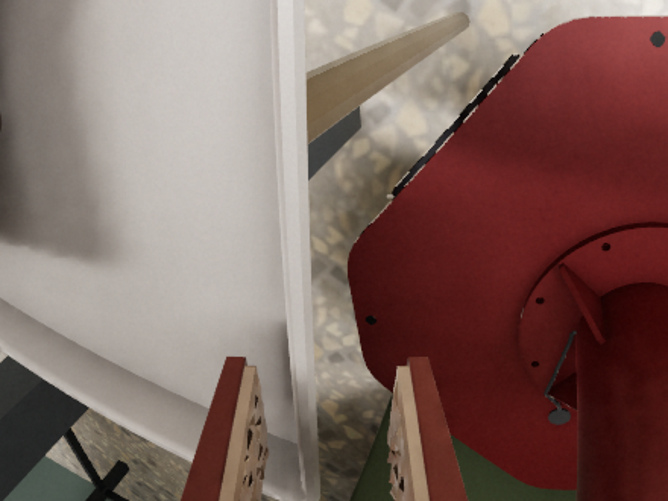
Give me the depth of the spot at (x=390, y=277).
roughly 52.7 cm

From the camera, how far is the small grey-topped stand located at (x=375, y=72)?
roughly 23.7 cm

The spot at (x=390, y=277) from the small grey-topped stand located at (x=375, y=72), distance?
roughly 31.5 cm

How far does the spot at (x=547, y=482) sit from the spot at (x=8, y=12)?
roughly 75.8 cm

